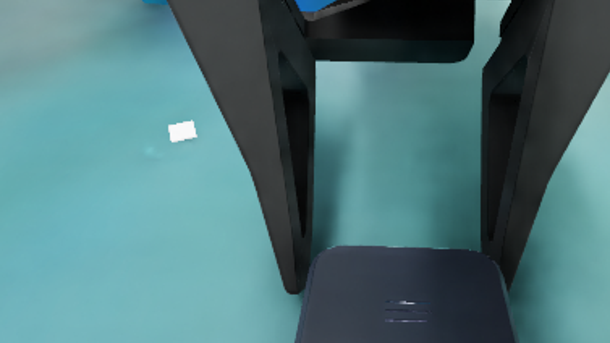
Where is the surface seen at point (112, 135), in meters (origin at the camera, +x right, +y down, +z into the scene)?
(-0.078, -0.013, 0.203)

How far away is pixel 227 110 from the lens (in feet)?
0.320

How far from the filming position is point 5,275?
0.477 feet

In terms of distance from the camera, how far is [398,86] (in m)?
0.212

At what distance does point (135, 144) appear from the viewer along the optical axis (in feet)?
0.640

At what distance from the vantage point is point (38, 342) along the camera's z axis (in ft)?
0.407

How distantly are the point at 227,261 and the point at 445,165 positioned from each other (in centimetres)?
8.9

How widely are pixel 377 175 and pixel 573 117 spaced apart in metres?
0.085

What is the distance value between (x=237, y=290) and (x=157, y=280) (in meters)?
0.025

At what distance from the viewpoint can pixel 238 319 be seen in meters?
0.119

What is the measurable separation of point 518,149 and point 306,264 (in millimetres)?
65

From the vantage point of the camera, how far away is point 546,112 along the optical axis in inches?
3.25

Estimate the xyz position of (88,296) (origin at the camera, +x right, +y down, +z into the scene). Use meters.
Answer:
(-0.061, 0.038, 0.134)

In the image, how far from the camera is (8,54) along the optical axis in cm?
27.9

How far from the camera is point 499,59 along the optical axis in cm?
11.8

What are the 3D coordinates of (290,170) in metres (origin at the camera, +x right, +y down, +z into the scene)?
(-0.002, 0.001, 0.105)
